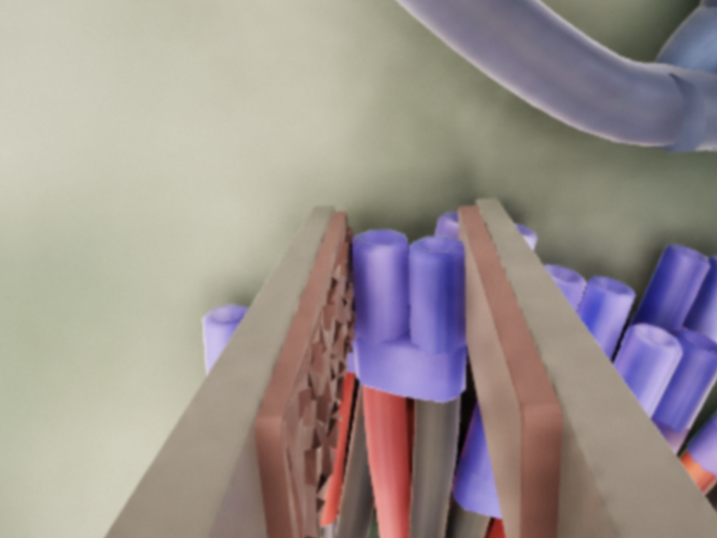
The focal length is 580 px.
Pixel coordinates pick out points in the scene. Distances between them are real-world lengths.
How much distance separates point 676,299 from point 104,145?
0.103 meters

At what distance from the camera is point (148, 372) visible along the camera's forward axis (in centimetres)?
12.1

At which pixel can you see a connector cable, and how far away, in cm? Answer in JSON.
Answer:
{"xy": [423, 370], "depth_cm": 9.1}

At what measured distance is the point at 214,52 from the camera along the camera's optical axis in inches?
3.77

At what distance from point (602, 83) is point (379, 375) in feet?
0.182

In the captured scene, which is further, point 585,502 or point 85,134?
point 85,134

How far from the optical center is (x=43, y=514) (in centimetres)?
13.7

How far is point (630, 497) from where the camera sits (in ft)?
0.114

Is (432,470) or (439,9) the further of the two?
(432,470)

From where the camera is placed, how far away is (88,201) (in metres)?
0.108

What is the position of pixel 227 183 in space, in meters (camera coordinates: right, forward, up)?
(-0.023, 0.104, 0.015)

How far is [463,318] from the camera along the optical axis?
0.089 m

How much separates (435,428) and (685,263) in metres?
0.051

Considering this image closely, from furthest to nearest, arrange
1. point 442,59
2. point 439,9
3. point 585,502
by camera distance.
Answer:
point 442,59 → point 439,9 → point 585,502

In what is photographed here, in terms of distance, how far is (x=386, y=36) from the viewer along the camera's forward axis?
0.093 m

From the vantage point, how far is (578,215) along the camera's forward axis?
0.102m

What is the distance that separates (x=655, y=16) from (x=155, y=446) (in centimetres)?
12.5

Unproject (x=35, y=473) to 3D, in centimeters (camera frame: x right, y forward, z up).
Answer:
(-6.6, 13.3, -4.2)
